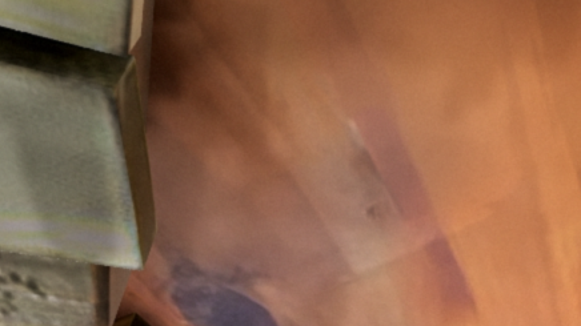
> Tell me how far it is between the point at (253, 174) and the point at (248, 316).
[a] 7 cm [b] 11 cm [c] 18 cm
[a] 7 cm
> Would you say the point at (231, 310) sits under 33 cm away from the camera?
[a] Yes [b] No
[a] Yes
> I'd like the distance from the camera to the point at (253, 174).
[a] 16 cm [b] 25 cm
[a] 16 cm
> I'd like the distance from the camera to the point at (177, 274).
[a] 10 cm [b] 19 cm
[b] 19 cm
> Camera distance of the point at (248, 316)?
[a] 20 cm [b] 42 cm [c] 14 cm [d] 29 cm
[a] 20 cm
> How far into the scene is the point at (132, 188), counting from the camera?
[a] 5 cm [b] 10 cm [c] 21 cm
[b] 10 cm
